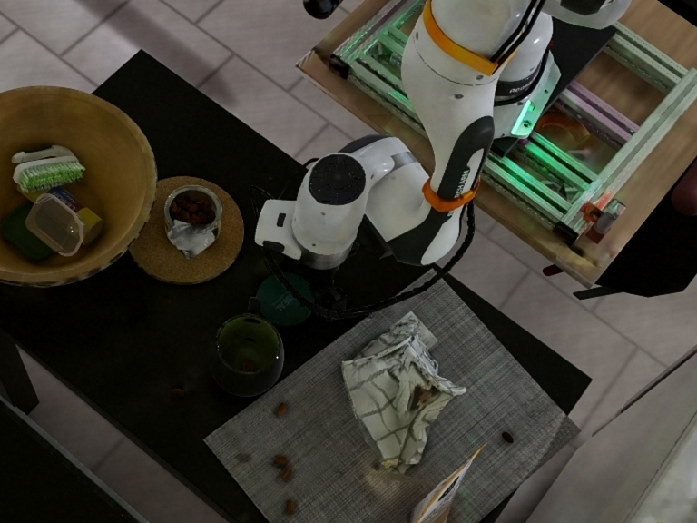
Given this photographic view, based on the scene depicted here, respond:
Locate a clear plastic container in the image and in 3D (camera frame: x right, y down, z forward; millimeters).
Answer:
(47, 207), at (-428, -77, 1495)

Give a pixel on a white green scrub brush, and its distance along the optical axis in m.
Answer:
(26,174), 1.503 m

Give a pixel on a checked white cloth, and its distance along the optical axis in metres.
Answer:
[377,381], 1.490 metres

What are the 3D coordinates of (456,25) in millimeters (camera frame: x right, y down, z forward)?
(112, -245, 1100)

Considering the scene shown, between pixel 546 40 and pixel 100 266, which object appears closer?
pixel 100 266

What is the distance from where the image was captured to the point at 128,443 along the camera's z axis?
2.208 metres

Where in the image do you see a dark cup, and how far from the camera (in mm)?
[225, 353], 1523 mm

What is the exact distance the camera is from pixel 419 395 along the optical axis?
1463 mm

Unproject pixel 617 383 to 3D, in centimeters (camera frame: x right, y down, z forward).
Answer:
(61.4, 27.8, 242.0)

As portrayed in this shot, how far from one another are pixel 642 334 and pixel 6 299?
5.003ft

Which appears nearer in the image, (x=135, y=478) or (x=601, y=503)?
(x=601, y=503)

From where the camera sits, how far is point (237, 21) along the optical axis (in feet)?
8.888

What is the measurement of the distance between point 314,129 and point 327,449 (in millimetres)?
1255

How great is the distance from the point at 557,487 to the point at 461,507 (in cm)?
74.3

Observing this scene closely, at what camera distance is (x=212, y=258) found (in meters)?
1.591

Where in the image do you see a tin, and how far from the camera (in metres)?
[200, 214], 1.582 metres

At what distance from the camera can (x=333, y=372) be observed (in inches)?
60.89

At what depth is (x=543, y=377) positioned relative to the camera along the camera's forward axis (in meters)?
1.592

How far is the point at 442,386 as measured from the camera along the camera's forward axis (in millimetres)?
1443

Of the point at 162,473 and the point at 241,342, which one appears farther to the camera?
the point at 162,473

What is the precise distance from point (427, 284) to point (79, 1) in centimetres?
161.8

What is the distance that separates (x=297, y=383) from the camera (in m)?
1.532
